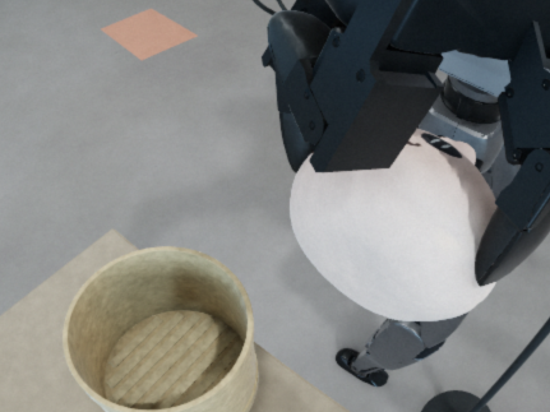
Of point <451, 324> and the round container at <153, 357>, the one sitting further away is point <451, 324>.
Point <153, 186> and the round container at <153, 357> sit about 120.5 centimetres from each other.
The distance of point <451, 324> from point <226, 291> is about 49.8 centimetres.
